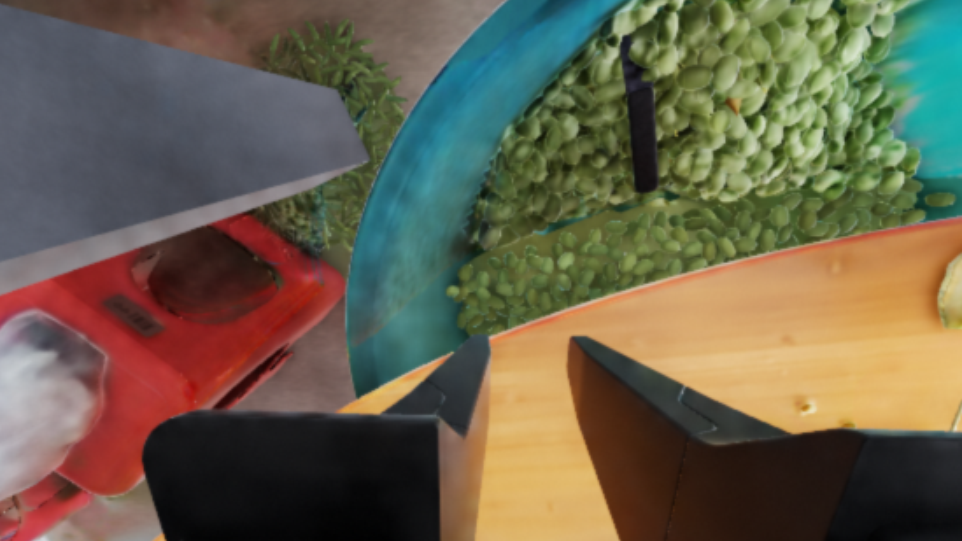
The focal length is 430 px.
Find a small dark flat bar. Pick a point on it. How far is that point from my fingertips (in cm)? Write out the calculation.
Where the fingertips would meet: at (530, 356), depth ≈ 11.2 cm
Small dark flat bar: at (638, 91), depth ≈ 23.2 cm
Ahead = object depth - fingertip depth = 23.2 - 11.2 = 12.0 cm
Right of the fingertips ≈ 8.4 cm
Down from the fingertips ≈ -12.3 cm
Total distance = √(ahead² + right² + down²) = √(12.0² + 8.4² + (-12.3)²) = 19.1 cm
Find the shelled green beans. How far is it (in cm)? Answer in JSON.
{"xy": [763, 191], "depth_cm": 27.2}
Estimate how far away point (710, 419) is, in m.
0.063
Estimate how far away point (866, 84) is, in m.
0.249
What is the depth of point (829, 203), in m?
0.274
